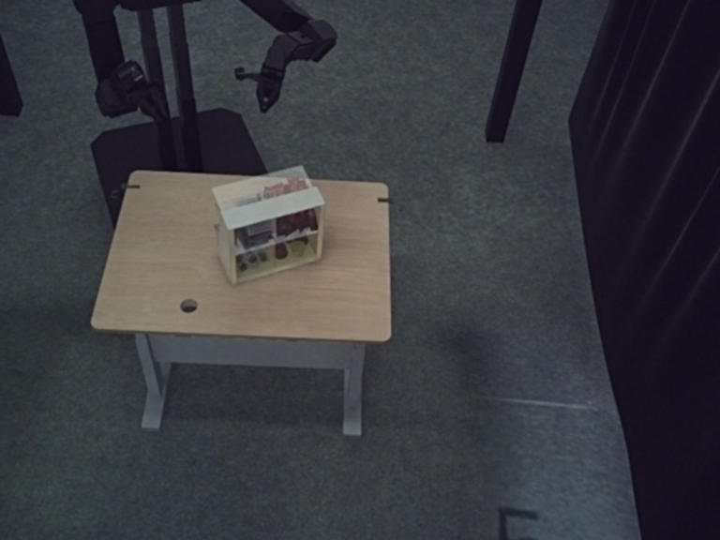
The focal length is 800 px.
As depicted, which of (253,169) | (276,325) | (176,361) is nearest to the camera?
(276,325)

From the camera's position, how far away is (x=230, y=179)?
2.504 m

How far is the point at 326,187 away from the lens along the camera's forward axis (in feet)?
8.231

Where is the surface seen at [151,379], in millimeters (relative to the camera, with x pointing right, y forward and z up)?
(-673, 2596, -353)

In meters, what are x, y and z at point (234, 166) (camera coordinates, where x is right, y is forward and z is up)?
(-0.484, 3.106, 0.400)

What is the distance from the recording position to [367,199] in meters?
2.490

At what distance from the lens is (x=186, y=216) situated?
2.395 meters

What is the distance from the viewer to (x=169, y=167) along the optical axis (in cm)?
299.8

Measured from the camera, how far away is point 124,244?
2.310 m

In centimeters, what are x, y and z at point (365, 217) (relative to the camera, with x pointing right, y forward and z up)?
(1.6, 243.9, 15.8)

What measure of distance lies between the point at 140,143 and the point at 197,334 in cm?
128.3

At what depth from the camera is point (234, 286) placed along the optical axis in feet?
7.354

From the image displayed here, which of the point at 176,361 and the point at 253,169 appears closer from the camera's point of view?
the point at 176,361

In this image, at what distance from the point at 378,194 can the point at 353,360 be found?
0.523 meters

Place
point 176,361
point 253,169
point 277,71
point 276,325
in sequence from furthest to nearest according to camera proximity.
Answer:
point 253,169, point 176,361, point 277,71, point 276,325

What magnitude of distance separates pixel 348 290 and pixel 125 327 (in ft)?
2.005

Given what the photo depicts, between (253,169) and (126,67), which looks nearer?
(126,67)

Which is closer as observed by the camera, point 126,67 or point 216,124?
point 126,67

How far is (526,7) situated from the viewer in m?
3.111

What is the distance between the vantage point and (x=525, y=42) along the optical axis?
3238 millimetres

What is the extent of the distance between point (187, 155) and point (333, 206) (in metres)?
0.831

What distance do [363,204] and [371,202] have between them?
30mm

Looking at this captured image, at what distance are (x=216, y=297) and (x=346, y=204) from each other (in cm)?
51.7
